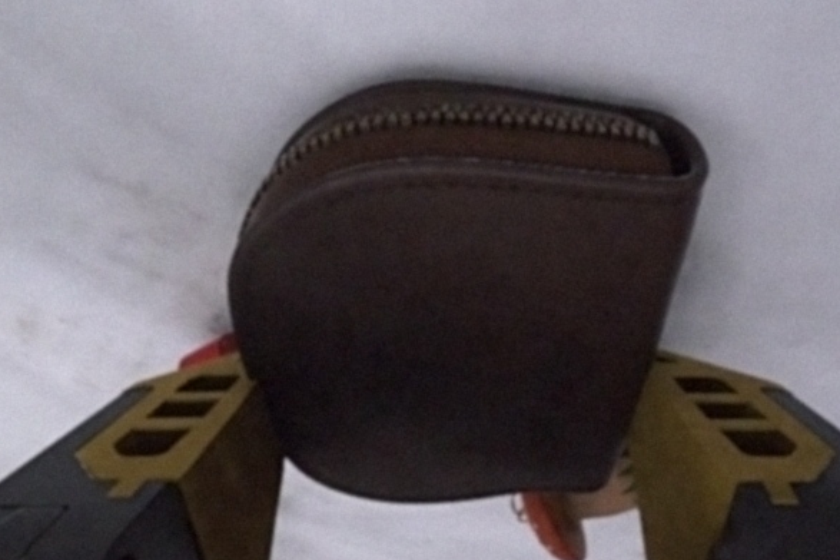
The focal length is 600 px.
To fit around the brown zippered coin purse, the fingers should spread 3 inches.
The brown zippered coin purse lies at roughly 4 inches from the camera.
